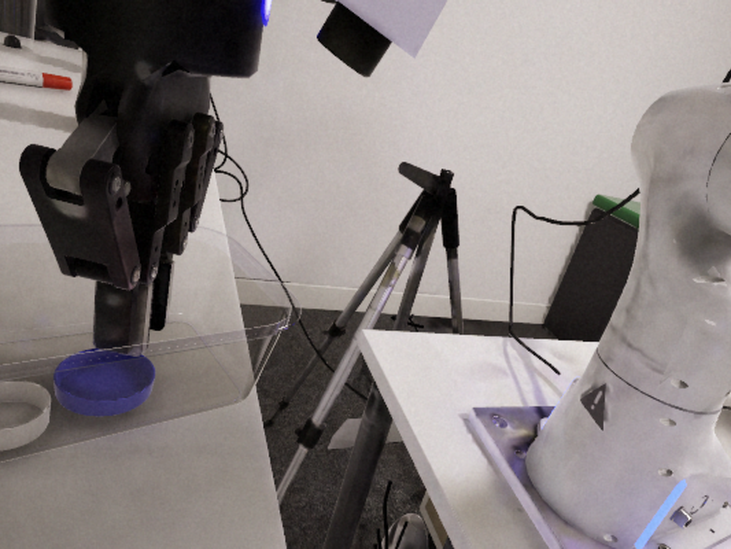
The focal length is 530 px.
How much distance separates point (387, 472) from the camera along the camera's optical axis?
1512 millimetres

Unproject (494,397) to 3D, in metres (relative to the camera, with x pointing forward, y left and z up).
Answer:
(0.657, -0.161, -0.153)

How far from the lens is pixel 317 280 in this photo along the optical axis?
2.249m

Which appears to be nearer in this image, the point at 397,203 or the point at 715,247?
the point at 715,247

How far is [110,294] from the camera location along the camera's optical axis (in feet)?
0.733

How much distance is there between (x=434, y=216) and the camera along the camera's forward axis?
2.918 feet

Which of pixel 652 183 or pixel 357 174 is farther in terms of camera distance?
pixel 357 174

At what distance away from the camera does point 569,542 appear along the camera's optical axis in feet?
1.492

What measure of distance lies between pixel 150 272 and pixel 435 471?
15.12 inches

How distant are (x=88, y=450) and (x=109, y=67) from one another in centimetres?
14.7

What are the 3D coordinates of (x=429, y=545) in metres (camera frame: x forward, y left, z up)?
(0.901, -0.110, -0.460)

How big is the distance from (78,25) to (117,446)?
0.520 feet

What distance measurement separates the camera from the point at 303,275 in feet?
7.277

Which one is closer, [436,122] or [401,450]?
[401,450]

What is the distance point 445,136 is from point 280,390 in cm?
116.6

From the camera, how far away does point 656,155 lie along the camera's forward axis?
1.444ft

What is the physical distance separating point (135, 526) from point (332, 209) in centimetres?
196.1

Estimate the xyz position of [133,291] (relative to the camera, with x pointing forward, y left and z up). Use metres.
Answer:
(0.225, 0.096, -0.007)

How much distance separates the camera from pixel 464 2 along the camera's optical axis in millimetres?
1906

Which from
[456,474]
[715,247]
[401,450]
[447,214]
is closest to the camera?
[715,247]

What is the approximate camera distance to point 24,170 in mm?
163

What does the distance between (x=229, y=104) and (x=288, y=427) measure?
1086 mm

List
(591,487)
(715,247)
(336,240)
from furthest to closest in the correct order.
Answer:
(336,240), (591,487), (715,247)
